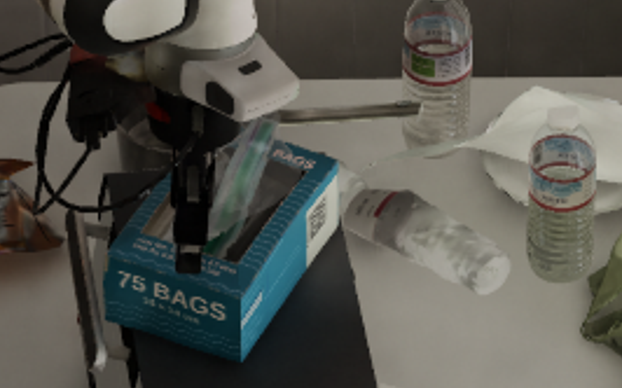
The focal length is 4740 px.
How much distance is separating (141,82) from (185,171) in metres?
0.083

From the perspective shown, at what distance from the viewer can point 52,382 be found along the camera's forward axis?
14.064 ft

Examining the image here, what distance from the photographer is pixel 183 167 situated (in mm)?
3835

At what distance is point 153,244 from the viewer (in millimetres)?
4002

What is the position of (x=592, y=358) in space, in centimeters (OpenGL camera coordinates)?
(25.7, -15.0, -431.6)

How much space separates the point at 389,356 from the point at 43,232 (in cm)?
34.9

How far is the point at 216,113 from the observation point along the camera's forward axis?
3814 mm

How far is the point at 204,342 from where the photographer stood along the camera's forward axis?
4.012m

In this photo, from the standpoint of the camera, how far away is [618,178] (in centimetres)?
446.0

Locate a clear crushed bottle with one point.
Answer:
(478, 255)

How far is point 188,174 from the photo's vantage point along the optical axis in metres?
3.837

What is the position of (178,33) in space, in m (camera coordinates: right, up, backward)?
(-0.104, 0.126, -3.742)

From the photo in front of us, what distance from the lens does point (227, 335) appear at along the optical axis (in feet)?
13.104

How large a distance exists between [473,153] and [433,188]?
6.4cm

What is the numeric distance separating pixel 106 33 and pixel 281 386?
1.402ft
